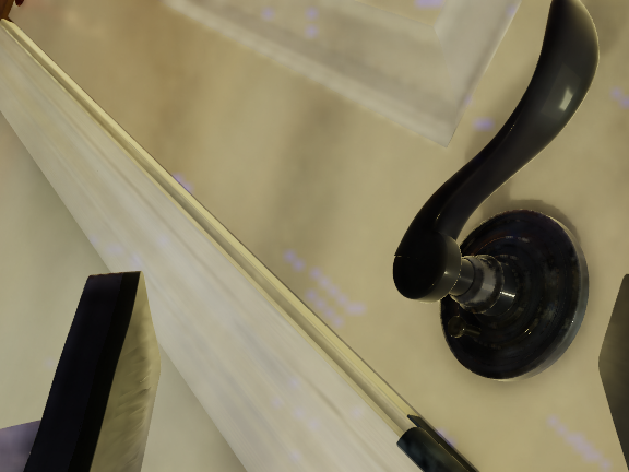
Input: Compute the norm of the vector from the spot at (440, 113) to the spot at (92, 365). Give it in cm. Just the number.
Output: 30.2
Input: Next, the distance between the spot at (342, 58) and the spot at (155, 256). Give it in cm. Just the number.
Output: 17.5
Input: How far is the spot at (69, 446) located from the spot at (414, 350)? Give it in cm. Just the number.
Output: 26.0
